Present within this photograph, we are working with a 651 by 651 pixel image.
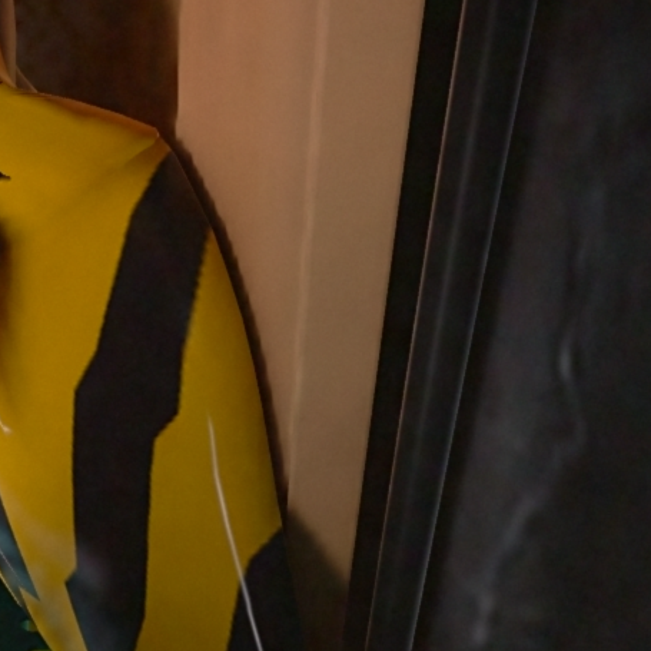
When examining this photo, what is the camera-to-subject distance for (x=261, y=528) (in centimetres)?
8.0

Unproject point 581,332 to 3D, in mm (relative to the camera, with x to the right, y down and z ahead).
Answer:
(19, 1, 71)

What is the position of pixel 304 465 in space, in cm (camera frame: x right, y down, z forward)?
(-0.2, 1.3, 8.1)

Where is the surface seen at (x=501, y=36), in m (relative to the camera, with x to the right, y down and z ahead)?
(0.011, -0.018, 0.061)

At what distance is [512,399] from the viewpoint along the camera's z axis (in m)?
0.080

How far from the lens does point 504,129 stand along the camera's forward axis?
65 mm

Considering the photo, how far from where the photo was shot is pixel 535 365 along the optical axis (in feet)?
0.250

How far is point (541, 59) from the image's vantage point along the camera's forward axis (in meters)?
0.071

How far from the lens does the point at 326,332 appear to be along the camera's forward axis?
0.245 ft

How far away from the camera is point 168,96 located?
9.5 cm

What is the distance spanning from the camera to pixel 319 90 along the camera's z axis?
0.065m

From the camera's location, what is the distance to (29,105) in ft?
0.239
